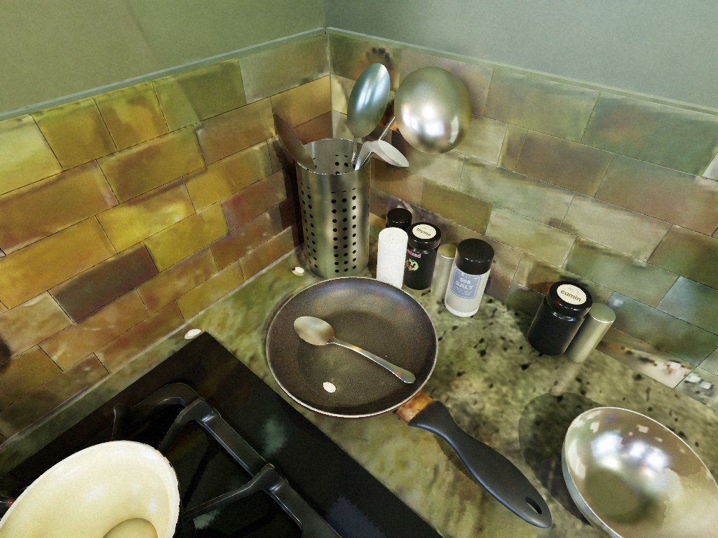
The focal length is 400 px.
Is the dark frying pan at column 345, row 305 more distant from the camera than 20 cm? Yes
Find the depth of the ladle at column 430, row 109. 40 cm
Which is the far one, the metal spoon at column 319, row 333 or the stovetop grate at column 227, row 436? The metal spoon
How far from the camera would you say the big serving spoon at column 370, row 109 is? 49 cm
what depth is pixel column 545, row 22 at 36 cm
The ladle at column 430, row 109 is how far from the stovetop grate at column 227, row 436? 38 cm
